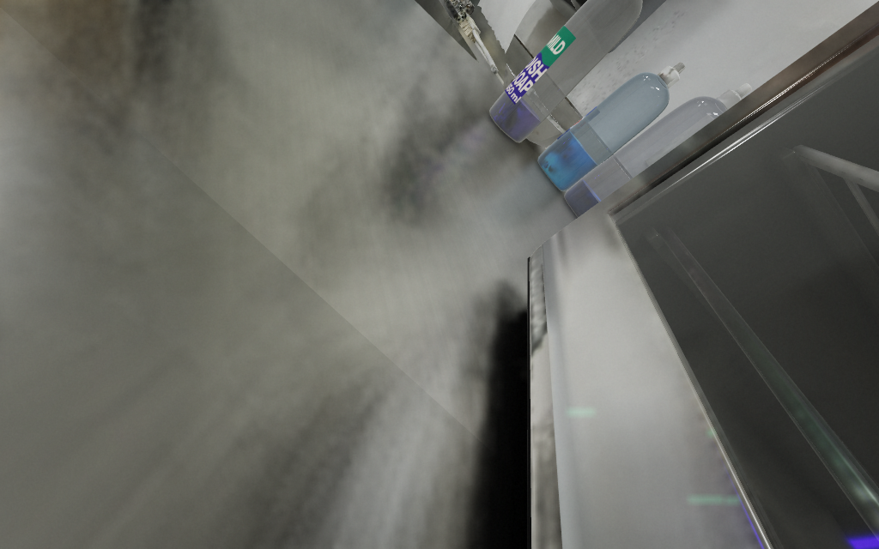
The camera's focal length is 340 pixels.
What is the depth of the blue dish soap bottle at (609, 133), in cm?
55.2
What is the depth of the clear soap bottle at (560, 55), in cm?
50.3
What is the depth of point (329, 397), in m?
0.11
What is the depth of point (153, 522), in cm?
6.7
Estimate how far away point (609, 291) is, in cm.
14.2
